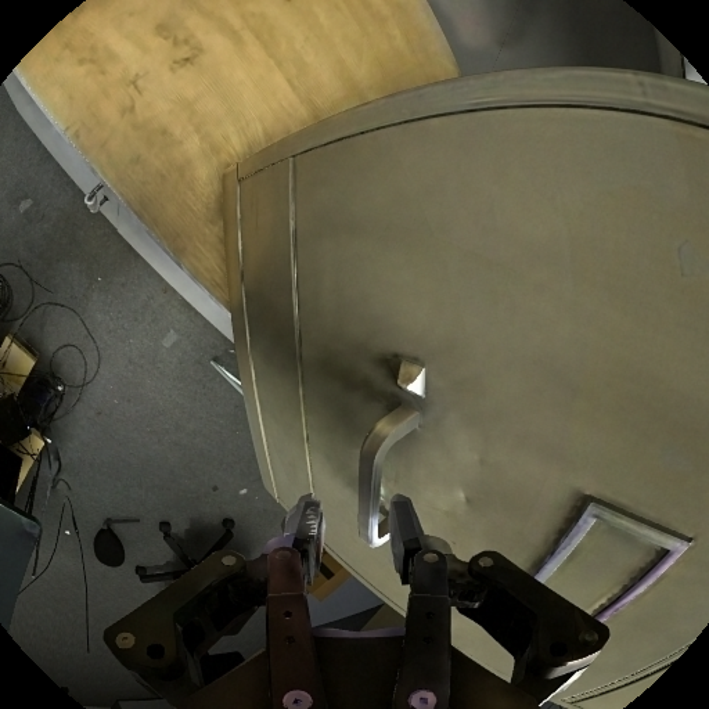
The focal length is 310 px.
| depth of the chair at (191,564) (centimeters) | 119.3 |
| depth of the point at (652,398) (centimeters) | 6.2 |
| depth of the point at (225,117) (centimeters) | 21.1 |
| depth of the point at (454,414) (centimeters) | 12.4 |
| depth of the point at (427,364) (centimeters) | 12.9 |
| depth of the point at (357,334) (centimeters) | 15.7 |
